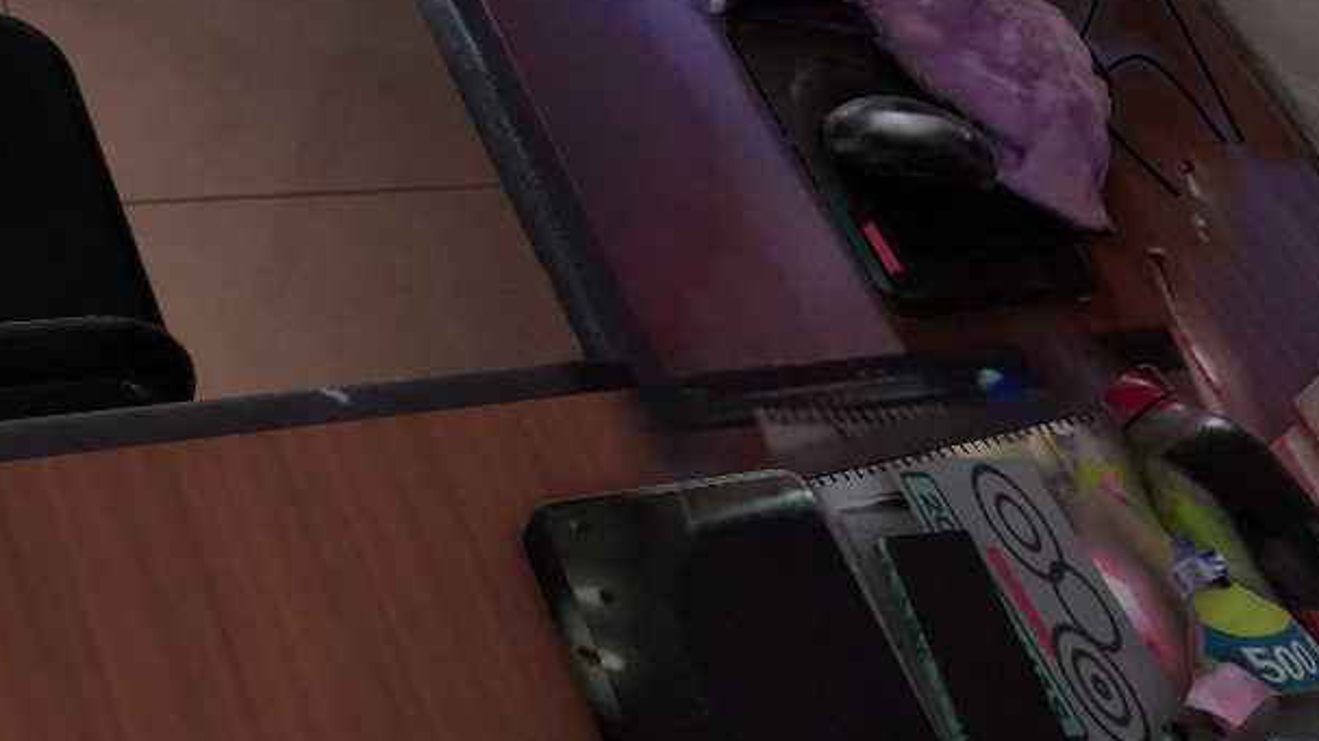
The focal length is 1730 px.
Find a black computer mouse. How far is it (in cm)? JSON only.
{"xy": [870, 153], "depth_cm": 104.6}
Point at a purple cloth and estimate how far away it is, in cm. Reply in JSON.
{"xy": [1059, 170], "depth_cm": 111.0}
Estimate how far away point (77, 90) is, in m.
1.434
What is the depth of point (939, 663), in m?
0.835
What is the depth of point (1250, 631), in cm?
86.4
